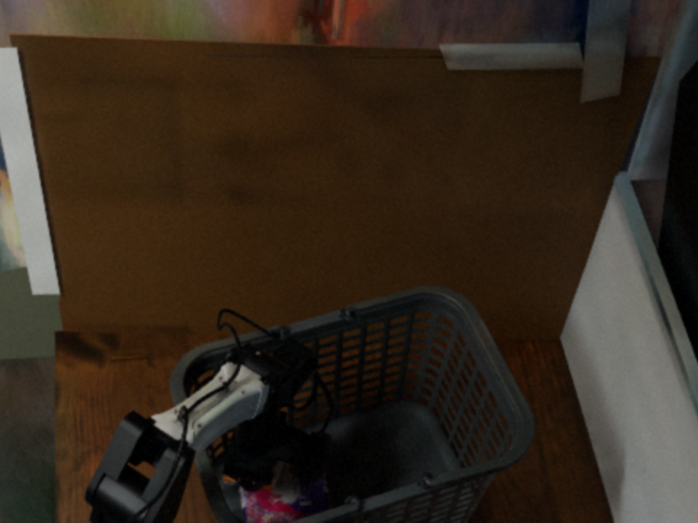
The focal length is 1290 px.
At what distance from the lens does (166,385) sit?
2023 millimetres

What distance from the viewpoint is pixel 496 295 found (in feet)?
6.678

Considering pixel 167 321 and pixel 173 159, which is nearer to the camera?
pixel 173 159

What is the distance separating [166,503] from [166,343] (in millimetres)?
649

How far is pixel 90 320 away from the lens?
2.053 meters

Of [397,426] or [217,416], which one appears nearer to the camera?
[217,416]

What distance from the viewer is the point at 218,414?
1520 millimetres

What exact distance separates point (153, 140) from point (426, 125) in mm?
372

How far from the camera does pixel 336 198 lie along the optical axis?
6.083ft

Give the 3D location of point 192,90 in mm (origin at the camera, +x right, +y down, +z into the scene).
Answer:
(-205, -224, 1688)

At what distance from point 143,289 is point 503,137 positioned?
2.020 ft

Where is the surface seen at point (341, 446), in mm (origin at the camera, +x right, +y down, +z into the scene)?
(-12, 279, 1943)

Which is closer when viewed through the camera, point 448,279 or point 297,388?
point 297,388

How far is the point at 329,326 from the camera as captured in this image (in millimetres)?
1789

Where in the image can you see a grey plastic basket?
[402, 438]

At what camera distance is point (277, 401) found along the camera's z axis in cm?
163.3

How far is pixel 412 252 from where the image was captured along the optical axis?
76.75 inches

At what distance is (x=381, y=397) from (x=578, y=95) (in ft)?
1.812
